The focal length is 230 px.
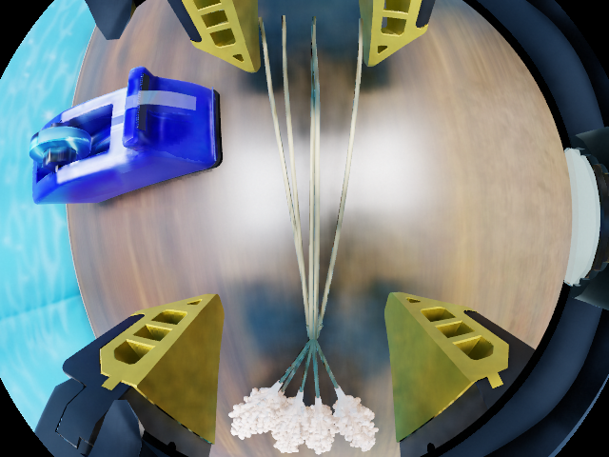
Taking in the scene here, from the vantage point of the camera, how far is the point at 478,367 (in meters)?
0.04

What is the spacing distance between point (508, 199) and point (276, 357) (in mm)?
196

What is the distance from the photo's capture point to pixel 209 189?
140 millimetres

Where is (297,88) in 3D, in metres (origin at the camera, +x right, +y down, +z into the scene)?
(-0.004, -0.087, 0.126)

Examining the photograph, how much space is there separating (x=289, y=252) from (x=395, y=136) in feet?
0.31

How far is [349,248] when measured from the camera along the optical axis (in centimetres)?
13.3

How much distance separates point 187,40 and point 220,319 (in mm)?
206

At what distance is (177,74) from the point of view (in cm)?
13.5

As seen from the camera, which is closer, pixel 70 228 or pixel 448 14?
pixel 448 14

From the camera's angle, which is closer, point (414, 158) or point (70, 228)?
point (414, 158)

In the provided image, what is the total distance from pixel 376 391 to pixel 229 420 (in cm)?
14.1

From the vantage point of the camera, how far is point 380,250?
0.13m

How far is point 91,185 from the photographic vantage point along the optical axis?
10.3cm

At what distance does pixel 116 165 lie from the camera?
0.304 feet

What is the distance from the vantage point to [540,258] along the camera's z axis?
115 millimetres

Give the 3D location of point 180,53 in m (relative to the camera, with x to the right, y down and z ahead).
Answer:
(-0.100, -0.141, 0.133)

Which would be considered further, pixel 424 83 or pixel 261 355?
pixel 261 355
